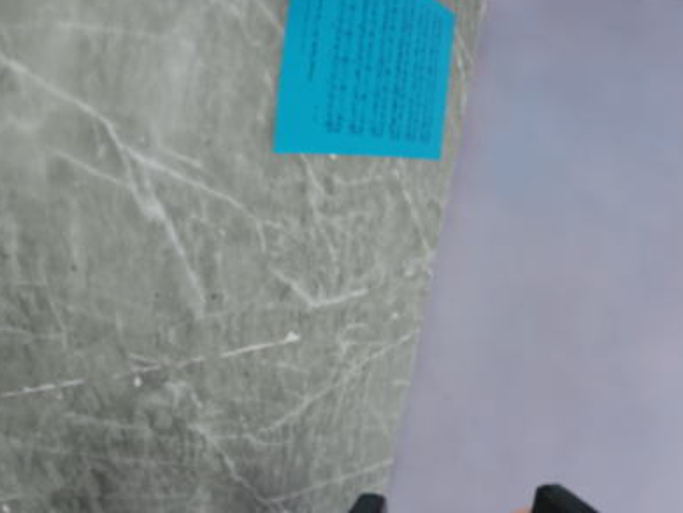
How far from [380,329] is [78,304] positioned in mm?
376

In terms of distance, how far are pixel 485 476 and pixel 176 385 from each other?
1.684 feet

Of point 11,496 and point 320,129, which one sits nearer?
point 11,496

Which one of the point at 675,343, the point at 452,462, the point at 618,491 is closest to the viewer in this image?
the point at 675,343

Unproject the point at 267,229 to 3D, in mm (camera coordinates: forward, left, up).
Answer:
(349, 62, 23)

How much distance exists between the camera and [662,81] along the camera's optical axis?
423mm

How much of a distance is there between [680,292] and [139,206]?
23.49 inches

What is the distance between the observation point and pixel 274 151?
333 mm

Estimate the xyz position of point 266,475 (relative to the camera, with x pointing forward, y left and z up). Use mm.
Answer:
(404, 87, -229)

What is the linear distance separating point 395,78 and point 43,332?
40.6cm

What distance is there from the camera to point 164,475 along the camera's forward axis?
300 mm

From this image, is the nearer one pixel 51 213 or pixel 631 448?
pixel 51 213

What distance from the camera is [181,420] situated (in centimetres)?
31.0

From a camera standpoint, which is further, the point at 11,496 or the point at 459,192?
the point at 459,192

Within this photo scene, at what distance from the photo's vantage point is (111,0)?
0.650 feet

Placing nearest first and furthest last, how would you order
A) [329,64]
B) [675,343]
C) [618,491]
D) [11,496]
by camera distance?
[11,496] < [329,64] < [675,343] < [618,491]

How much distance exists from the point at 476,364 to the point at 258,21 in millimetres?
532

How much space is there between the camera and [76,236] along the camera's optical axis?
0.733ft

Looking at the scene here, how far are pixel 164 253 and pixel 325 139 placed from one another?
0.179 m

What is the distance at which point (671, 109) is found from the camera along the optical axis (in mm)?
419

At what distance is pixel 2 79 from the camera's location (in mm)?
164

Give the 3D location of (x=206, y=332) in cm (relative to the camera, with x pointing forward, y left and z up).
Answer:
(31.9, 10.8, -5.8)

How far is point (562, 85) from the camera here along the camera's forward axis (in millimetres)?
515
